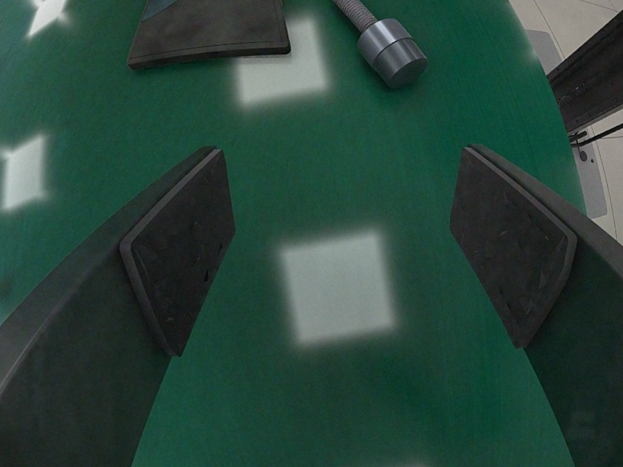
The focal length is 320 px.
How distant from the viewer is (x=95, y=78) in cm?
19.6

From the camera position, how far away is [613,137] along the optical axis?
0.86 metres

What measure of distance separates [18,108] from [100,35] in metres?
0.12

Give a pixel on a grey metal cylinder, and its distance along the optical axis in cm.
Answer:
[396, 56], 15.1 cm

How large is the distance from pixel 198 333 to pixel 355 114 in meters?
0.17

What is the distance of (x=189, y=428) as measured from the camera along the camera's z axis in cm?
17.8

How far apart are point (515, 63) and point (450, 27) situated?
57 mm

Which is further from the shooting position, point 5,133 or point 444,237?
point 5,133

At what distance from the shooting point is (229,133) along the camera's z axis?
0.608 feet

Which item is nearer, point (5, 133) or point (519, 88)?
point (519, 88)

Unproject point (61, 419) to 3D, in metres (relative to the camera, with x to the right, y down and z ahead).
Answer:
(-0.027, 0.020, 0.022)

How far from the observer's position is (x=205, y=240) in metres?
0.06

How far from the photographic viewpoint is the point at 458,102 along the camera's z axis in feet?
0.58

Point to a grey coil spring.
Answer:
[350, 3]

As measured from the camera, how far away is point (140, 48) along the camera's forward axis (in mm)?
183

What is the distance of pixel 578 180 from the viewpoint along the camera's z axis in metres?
0.17

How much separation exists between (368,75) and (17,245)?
0.32 meters

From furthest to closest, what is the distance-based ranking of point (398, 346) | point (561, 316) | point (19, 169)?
point (19, 169)
point (398, 346)
point (561, 316)

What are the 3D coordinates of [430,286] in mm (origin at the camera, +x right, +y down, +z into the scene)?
(69, 31, 174)

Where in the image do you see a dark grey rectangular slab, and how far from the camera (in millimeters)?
(185,28), 181 millimeters
